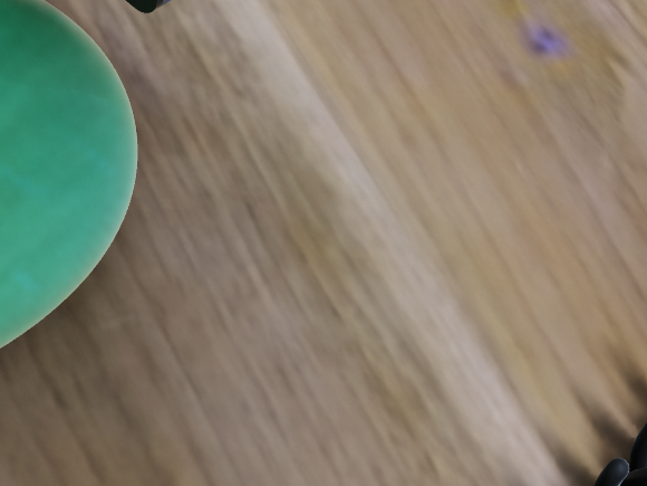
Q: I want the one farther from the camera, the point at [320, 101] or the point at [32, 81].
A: the point at [320, 101]
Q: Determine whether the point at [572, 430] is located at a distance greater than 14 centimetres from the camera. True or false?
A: true
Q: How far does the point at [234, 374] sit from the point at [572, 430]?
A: 6.5 centimetres
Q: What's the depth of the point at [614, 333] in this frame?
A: 24.9 centimetres
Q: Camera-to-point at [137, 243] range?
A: 23.9 centimetres
